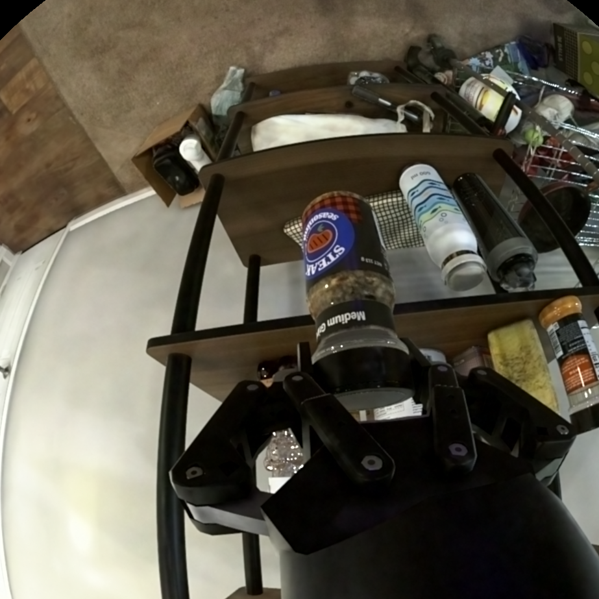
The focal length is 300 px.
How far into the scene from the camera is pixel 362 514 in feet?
0.18

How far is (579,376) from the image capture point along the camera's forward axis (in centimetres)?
18.6

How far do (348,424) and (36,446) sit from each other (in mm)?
1188

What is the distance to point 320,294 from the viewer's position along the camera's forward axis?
15.4 centimetres

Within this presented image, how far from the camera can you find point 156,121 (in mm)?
997

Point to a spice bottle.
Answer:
[330,230]

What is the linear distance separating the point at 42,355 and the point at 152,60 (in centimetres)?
119.4

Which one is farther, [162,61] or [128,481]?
[162,61]

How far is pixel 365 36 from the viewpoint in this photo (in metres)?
0.75

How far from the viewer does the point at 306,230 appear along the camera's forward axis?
18.6 cm

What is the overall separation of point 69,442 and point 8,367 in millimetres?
688

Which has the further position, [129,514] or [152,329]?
[152,329]

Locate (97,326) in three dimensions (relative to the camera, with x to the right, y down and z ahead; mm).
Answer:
(-699, 69, 858)

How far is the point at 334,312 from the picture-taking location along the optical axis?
0.479 ft

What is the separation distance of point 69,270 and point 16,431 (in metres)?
0.74

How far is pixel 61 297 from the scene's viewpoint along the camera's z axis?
99.9 centimetres

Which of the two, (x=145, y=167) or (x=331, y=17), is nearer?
(x=331, y=17)

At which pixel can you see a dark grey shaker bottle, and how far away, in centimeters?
(490, 222), 40.6 centimeters

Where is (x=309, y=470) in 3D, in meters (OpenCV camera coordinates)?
(0.003, 0.048, 0.074)
